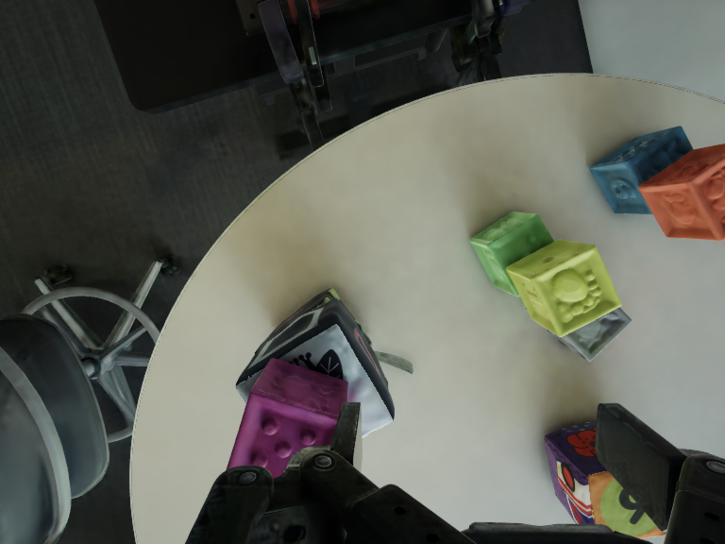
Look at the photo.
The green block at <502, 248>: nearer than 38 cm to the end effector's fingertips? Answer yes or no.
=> yes
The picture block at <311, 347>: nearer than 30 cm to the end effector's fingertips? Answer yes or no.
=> yes
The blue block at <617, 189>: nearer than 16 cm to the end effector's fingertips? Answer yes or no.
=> no
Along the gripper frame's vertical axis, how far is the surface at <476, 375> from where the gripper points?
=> 8.8 cm down
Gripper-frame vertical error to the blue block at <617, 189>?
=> 10.4 cm up
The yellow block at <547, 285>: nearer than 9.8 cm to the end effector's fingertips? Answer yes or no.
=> no
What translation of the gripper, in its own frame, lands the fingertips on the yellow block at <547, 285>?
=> 9.1 cm to the right; 2.6 cm up; 15.9 cm forward
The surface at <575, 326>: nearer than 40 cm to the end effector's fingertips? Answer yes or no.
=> yes
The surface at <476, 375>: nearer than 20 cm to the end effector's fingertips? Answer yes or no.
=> no
